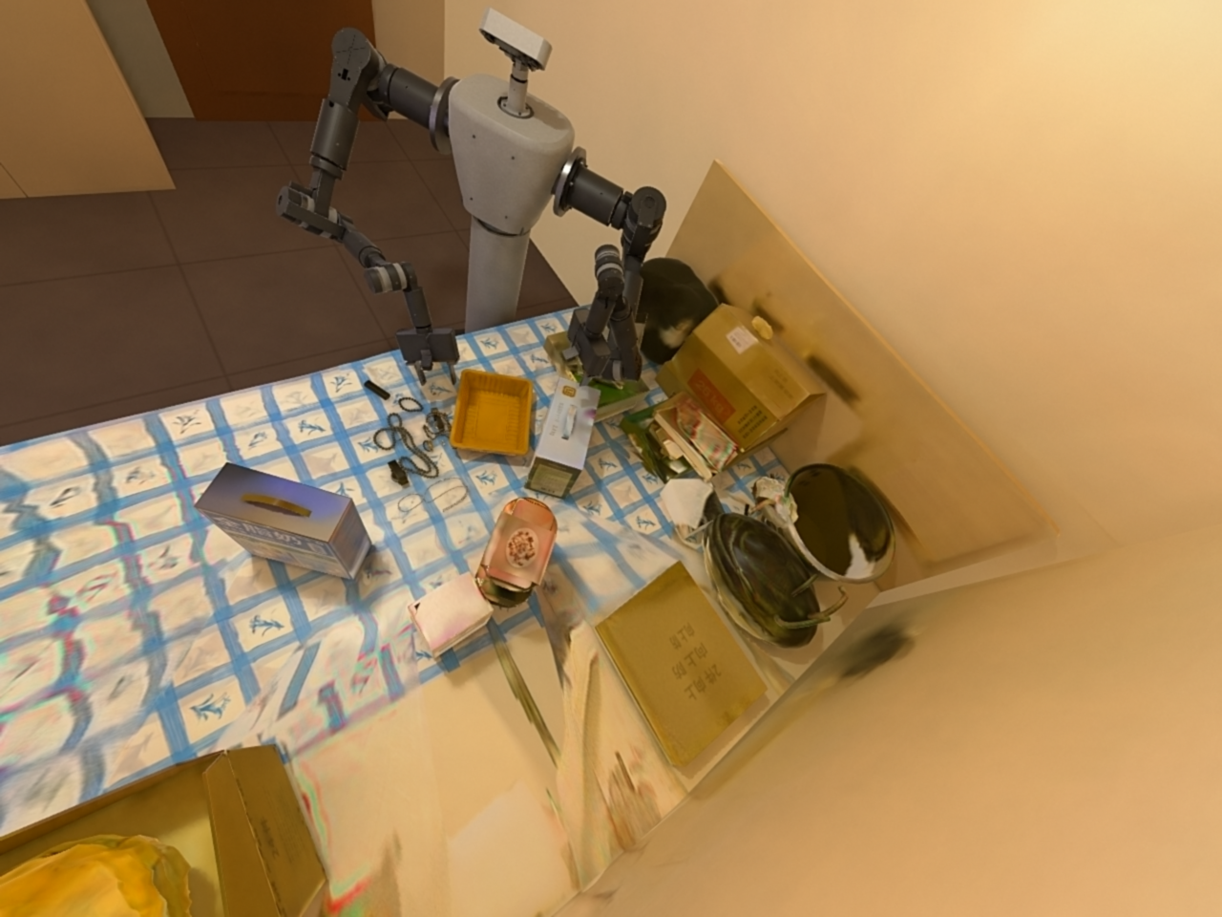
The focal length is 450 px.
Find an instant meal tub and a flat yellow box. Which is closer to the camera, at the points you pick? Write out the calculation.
Instant meal tub: at (506, 561), depth ≈ 96.6 cm
Flat yellow box: at (659, 668), depth ≈ 113.4 cm
Compare the depths: 96.6 < 113.4
Closer: instant meal tub
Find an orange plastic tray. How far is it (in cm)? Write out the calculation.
Pixel: (480, 416)
Edges: (455, 407), (530, 419)
Span in the image = √((530 − 455)² + (419 − 407)²) = 76 px
Real span ≈ 21.7 cm
Depth = focal length × real span ÷ span in the image = 450 × 21.7 ÷ 76 = 128.5 cm
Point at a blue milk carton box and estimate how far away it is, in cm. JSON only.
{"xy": [313, 513], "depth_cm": 85.8}
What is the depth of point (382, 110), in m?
1.274
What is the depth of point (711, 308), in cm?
160.8
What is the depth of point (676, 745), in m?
1.064
